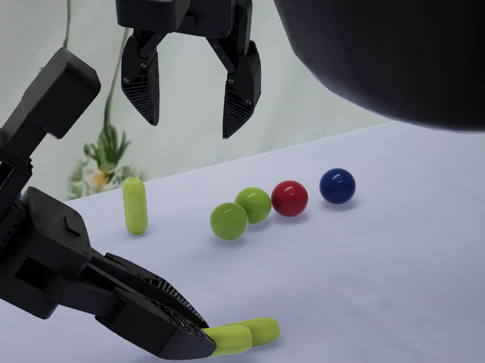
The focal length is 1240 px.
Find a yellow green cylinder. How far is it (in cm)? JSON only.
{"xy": [137, 223], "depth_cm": 112.4}
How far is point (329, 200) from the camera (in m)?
1.165
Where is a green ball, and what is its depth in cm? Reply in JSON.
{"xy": [223, 224], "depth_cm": 109.4}
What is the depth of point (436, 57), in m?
0.539
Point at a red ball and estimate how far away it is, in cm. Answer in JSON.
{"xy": [288, 202], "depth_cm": 113.4}
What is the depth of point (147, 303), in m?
0.861
